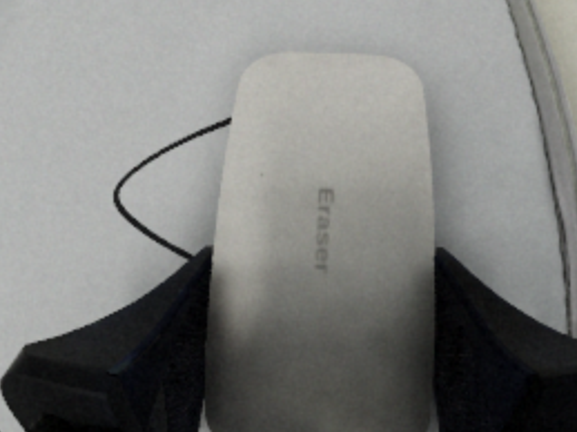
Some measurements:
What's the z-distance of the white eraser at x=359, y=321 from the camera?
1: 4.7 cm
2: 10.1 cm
2
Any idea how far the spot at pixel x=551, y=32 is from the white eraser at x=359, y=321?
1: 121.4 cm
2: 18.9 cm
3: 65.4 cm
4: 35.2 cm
2
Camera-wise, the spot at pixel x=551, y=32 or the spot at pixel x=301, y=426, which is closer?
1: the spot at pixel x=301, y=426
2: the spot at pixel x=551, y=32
1
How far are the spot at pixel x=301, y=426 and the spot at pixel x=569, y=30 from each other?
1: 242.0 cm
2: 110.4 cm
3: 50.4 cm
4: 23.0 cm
4
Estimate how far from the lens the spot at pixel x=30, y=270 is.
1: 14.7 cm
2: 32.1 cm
1
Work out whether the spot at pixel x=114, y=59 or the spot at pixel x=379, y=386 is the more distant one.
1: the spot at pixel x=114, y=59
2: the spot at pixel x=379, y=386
1
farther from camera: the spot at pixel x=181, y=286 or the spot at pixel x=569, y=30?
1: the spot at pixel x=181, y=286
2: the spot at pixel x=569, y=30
2
